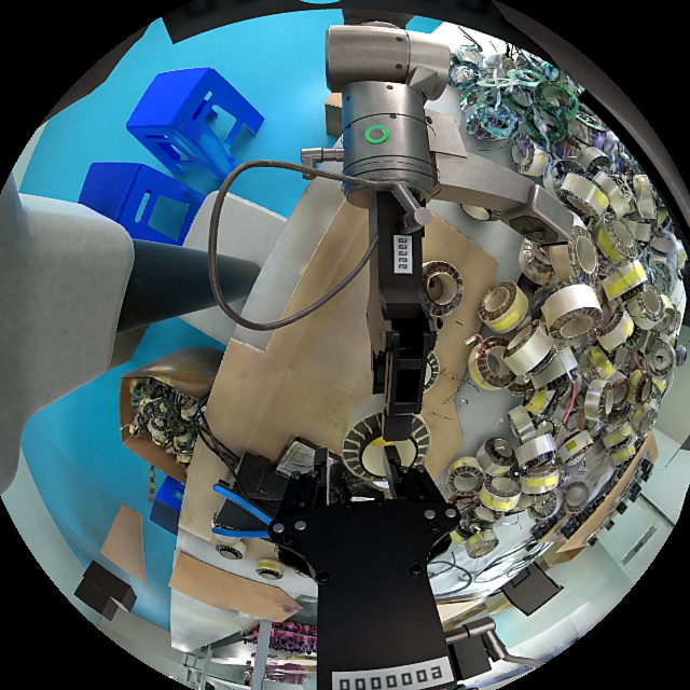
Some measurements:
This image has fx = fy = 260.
the heap stator @ (539, 150) target offset from the gripper tips (cm; positive means left and up and forward): -26.4, +32.1, +11.9
closer_to_gripper the point at (469, 109) or the point at (571, 265): point at (571, 265)
required lateral move for the point at (501, 260): right
axial distance tip to the point at (501, 260) (cm): 18.5
up-down alignment to the point at (501, 260), tool frame (cm; positive means up): +15.6
